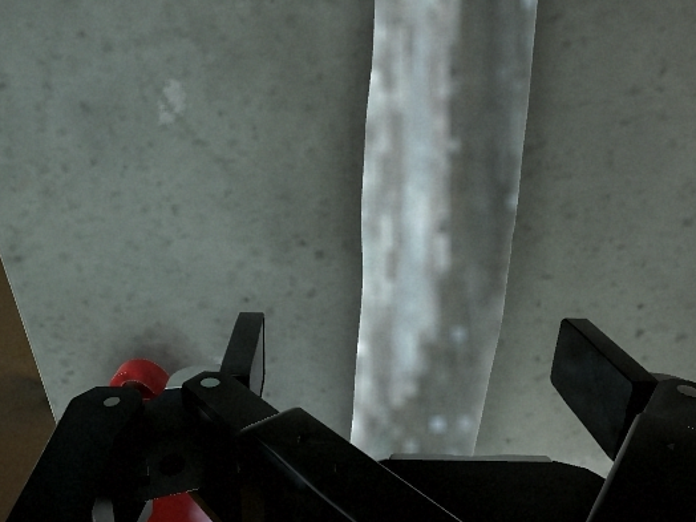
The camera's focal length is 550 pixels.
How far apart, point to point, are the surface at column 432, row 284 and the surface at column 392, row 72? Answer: 5.9 cm
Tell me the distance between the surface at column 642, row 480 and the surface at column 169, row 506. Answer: 17.8 cm
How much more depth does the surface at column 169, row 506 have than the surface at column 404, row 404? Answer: 3.8 cm
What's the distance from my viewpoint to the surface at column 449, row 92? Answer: 14.0 cm
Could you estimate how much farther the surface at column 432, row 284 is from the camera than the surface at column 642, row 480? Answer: 6.9 cm
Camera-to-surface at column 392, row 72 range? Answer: 14.9 cm
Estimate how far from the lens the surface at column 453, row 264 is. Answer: 15.1 cm
